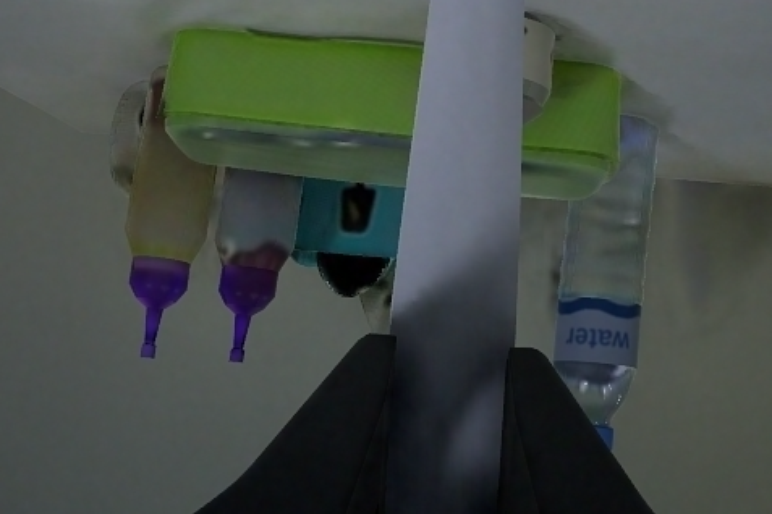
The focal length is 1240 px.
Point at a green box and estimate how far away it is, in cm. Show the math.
Pixel: (214, 78)
Opposite edges: (287, 125), (291, 37)
Span in pixels = sqrt((291 - 287)^2 + (125 - 37)^2) = 88 px
True span: about 6.0 cm
Distance = focal length * true span / span in pixels = 1240 * 6.0 / 88 = 84.5 cm
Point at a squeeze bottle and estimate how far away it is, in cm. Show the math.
Pixel: (162, 277)
Opposite edges: (128, 207), (208, 220)
Span in pixels = sqrt((208 - 128)^2 + (220 - 207)^2) = 81 px
True span: about 5.7 cm
Distance = focal length * true span / span in pixels = 1240 * 5.7 / 81 = 87.3 cm
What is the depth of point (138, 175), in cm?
88.5
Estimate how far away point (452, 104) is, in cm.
11.3
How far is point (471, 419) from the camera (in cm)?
11.1
